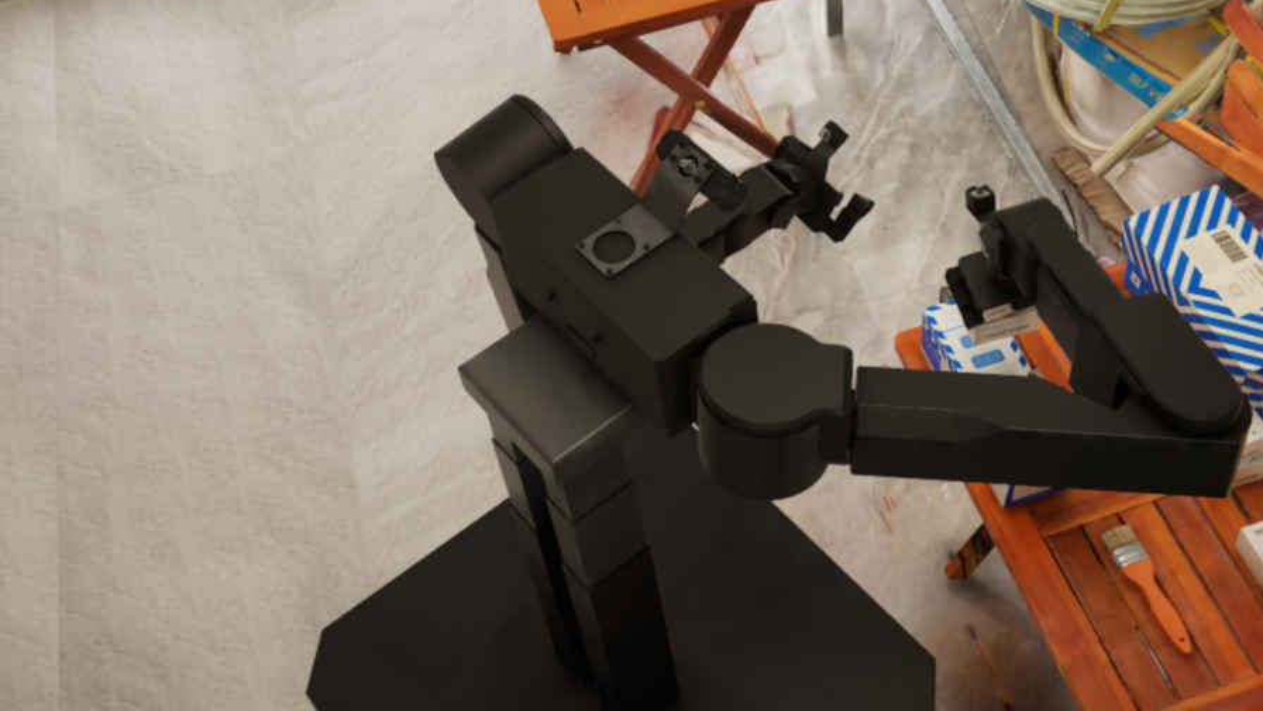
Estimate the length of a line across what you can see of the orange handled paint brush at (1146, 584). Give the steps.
True size ≈ 16.1 cm
Endpoints: (1112, 529), (1190, 654)
Size in the image = sqrt((1190 - 1112)^2 + (654 - 529)^2) = 147 px
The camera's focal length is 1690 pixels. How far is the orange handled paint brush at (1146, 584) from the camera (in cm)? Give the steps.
Depth = focal length * true size / size in the image = 1690 * 16.1 / 147 = 185.1 cm
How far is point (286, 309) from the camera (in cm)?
279.4
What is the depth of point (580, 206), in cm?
158.0
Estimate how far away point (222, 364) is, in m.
2.731
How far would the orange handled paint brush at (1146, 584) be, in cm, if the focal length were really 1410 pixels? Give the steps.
Depth = focal length * true size / size in the image = 1410 * 16.1 / 147 = 154.4 cm
